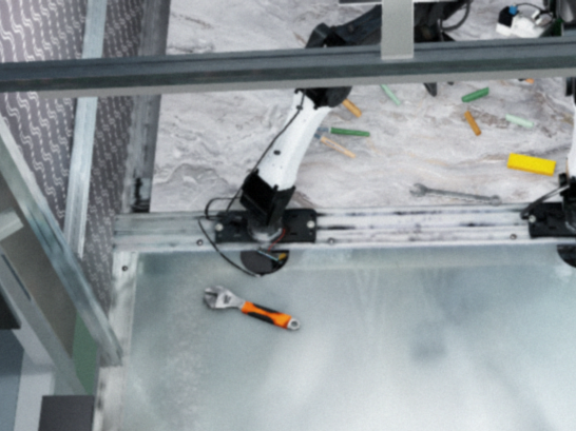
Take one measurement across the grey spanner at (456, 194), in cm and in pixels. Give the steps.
Physical size: about 15.8 cm
Edge pixels: (420, 190), (502, 200)
Size in the image = sqrt((502 - 420)^2 + (200 - 190)^2) = 83 px
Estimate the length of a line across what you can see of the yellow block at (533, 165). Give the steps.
Physical size: about 9.0 cm
Edge pixels: (508, 160), (554, 169)
Size in the image = sqrt((554 - 508)^2 + (169 - 160)^2) = 47 px
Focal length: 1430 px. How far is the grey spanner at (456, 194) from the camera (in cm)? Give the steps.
Depth = focal length * physical size / size in the image = 1430 * 15.8 / 83 = 272.2 cm
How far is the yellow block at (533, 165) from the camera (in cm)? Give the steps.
Depth = focal length * physical size / size in the image = 1430 * 9.0 / 47 = 273.8 cm
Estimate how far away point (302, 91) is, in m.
2.603
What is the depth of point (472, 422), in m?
2.563
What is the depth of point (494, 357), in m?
2.616
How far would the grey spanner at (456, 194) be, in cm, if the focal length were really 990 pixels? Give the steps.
Depth = focal length * physical size / size in the image = 990 * 15.8 / 83 = 188.5 cm
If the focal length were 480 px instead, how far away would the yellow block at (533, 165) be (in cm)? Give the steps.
Depth = focal length * physical size / size in the image = 480 * 9.0 / 47 = 91.9 cm
